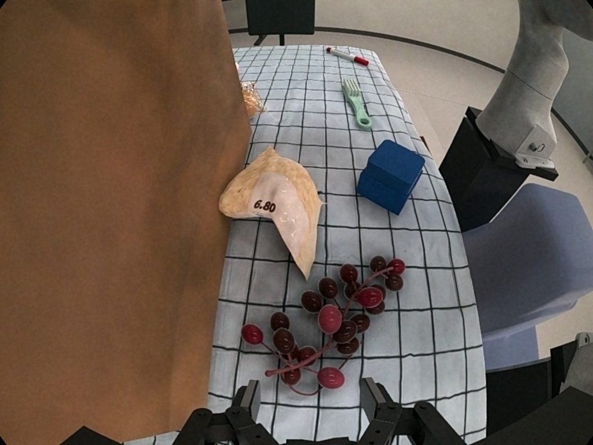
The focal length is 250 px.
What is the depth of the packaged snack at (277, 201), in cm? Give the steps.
Real size ≈ 10.8 cm
Opposite edges: (241, 172), (316, 233)
Apparent size = √((316 - 241)² + (233 - 172)²) = 97 px
Depth = focal length · real size / apparent size = 250 · 10.8 / 97 = 27.8 cm
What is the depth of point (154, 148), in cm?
12.3
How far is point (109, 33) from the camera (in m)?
0.063
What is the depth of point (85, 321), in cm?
7.5
